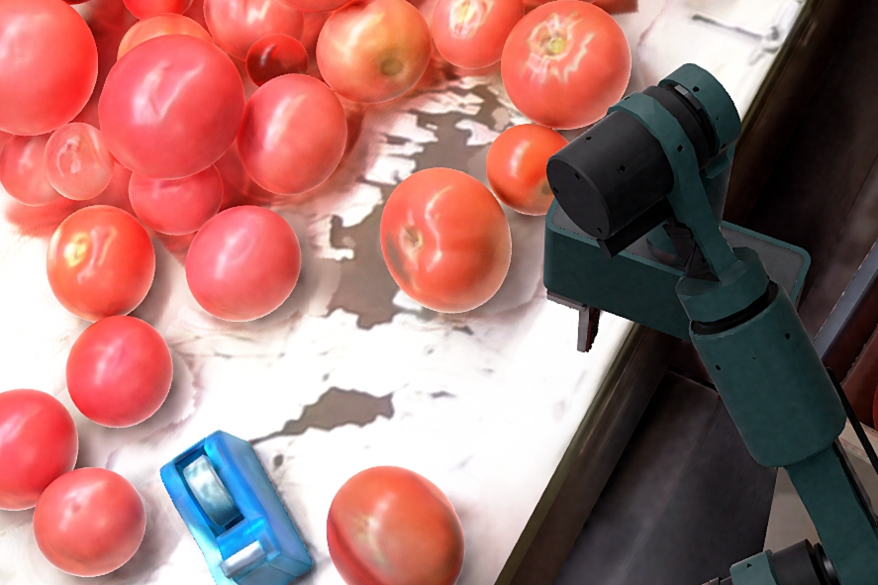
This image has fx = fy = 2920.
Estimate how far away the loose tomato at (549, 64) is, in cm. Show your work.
Actual size ≈ 8.8 cm
Opposite edges: (501, 64), (631, 64)
Size in pixels = 631 - 501 = 130 px
Depth = focal length * actual size / size in pixels = 2920 * 8.8 / 130 = 197.7 cm
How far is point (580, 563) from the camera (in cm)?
202.4
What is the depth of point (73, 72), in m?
2.049
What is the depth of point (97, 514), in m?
1.948
